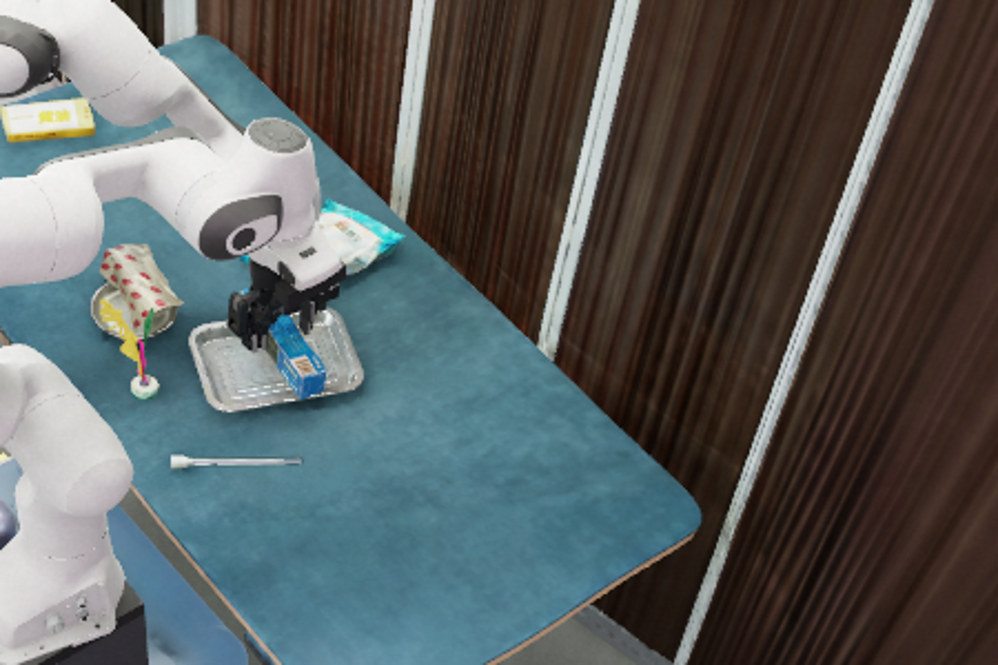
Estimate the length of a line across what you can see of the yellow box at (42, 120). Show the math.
Physical span: about 15.2 cm
Endpoints: (2, 124), (92, 116)
Span in pixels = sqrt((92 - 2)^2 + (124 - 116)^2) = 90 px
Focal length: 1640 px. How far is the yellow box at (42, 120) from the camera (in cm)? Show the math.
Distance = focal length * physical span / span in pixels = 1640 * 15.2 / 90 = 277.0 cm
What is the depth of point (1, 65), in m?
1.968
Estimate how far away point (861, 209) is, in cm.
211.1
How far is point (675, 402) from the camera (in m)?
2.615
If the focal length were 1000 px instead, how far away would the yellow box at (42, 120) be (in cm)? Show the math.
Distance = focal length * physical span / span in pixels = 1000 * 15.2 / 90 = 168.9 cm
